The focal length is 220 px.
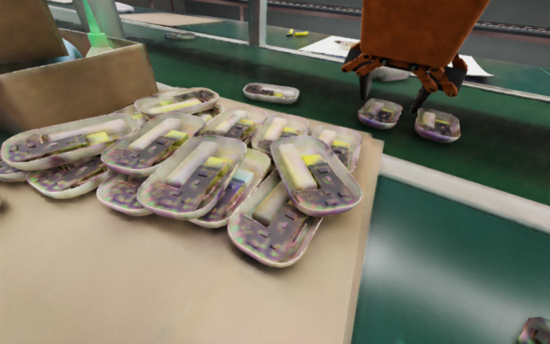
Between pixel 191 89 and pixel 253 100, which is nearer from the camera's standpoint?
pixel 191 89

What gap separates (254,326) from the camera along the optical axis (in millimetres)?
109

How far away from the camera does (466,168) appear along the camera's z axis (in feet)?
0.80

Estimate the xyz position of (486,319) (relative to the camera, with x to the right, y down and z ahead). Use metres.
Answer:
(0.116, 0.081, 0.122)

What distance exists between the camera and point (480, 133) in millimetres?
311

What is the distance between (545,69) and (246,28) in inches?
39.49

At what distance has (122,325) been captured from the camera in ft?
0.35

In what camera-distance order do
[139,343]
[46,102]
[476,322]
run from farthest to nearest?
[46,102], [476,322], [139,343]

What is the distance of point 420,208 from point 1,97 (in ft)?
1.20

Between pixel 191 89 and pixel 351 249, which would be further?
pixel 191 89

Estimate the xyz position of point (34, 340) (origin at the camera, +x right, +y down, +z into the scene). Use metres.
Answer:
(-0.107, 0.075, 0.100)

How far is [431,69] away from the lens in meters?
0.22

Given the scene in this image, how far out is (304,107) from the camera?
13.42 inches

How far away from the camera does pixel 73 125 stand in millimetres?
195

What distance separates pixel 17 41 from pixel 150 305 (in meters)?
0.27

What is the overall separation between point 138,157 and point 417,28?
0.24 m

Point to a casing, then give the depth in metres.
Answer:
(200, 175), 0.153 metres

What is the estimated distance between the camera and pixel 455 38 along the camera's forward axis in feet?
0.57
